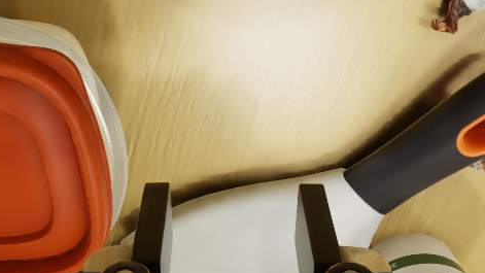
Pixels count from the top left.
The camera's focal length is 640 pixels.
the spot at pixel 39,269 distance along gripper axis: 6.7 centimetres
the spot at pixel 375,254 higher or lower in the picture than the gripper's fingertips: lower
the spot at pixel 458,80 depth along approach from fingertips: 14.9 centimetres
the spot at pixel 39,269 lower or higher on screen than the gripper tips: lower
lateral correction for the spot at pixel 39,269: left
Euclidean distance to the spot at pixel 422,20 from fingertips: 17.6 centimetres
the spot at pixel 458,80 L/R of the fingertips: right
